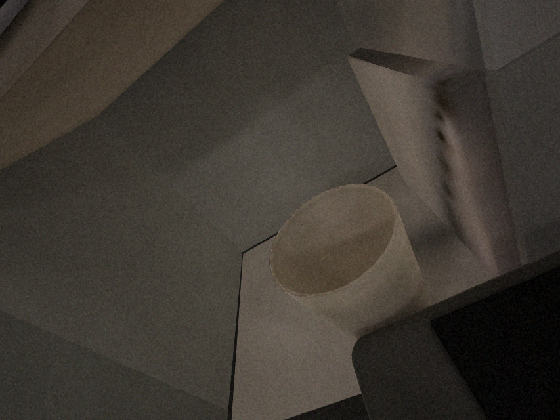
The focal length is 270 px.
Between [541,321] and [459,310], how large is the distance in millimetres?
80

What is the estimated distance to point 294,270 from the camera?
565 millimetres

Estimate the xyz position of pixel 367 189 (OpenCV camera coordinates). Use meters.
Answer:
(0.164, -0.039, 0.501)

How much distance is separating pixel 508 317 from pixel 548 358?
50mm

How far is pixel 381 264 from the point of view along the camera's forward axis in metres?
0.372

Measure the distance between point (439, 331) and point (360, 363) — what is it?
124 millimetres

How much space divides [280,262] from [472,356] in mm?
323

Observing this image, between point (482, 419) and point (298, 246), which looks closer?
point (482, 419)

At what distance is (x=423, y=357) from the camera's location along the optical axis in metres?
0.356

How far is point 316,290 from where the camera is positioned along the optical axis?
23.69 inches

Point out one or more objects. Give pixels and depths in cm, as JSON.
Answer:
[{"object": "waste bin", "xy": [358, 273], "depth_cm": 68.8}]

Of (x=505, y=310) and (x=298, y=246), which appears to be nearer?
(x=505, y=310)

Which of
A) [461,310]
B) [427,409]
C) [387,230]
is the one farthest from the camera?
[387,230]

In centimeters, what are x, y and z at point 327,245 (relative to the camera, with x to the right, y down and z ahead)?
(11.2, 8.3, 63.1)

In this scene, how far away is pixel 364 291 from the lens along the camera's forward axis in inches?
15.13

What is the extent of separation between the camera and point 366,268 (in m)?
0.682

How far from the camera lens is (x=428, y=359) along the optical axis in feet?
1.152

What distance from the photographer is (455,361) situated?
32.9 cm
